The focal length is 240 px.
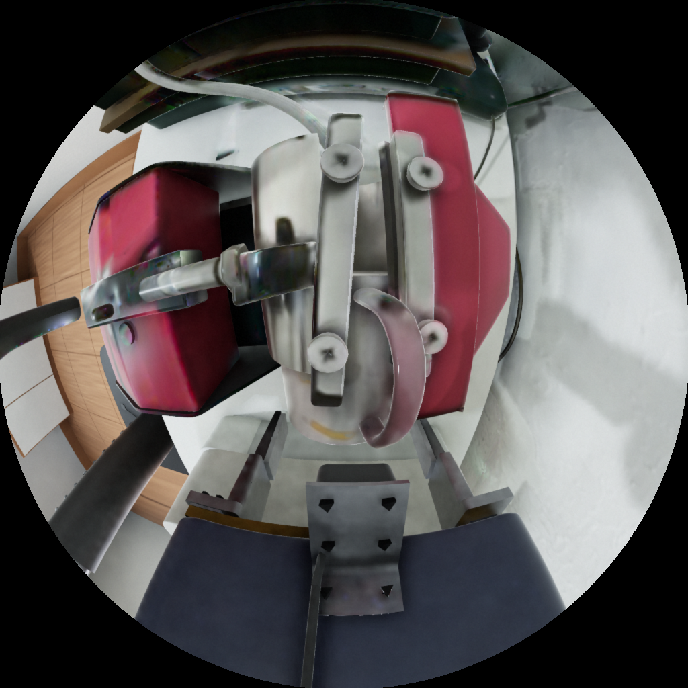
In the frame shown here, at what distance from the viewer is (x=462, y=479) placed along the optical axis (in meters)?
0.094

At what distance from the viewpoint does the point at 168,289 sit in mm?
89

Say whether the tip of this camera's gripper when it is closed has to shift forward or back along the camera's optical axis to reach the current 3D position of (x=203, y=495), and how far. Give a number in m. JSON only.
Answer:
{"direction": "back", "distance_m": 0.085}

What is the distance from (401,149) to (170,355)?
0.164 metres

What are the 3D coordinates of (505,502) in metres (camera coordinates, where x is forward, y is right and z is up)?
(0.076, 0.076, -0.074)

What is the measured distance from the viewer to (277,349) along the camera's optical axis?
120mm

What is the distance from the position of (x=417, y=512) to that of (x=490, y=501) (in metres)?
0.118

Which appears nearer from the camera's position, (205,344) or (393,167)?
(393,167)

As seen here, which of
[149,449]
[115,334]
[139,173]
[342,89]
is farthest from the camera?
[149,449]

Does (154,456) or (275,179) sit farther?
(154,456)

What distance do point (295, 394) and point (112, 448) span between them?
2.311 feet

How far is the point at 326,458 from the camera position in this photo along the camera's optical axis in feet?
0.765

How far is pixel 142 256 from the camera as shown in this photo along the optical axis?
0.099 m

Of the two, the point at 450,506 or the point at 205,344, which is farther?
the point at 205,344

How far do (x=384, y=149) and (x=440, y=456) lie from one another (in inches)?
6.11

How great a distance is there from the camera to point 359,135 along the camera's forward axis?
6.4cm

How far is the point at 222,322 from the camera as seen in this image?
182 millimetres

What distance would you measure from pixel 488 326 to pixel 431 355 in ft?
0.159

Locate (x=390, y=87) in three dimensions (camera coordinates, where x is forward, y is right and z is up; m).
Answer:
(0.139, 0.048, 0.263)

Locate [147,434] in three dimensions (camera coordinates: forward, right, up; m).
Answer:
(0.499, -0.579, -0.266)

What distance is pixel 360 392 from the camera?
0.121 metres

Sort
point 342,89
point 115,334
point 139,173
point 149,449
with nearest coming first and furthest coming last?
1. point 139,173
2. point 115,334
3. point 342,89
4. point 149,449

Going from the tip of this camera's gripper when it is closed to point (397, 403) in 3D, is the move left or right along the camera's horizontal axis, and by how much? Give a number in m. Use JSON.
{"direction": "right", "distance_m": 0.017}

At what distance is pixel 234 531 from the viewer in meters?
0.063

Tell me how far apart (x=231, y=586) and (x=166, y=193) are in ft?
0.630

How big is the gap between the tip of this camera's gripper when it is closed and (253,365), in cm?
9.5

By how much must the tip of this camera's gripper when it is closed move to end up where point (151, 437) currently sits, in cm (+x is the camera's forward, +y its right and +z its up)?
(34.1, -57.3, -22.0)
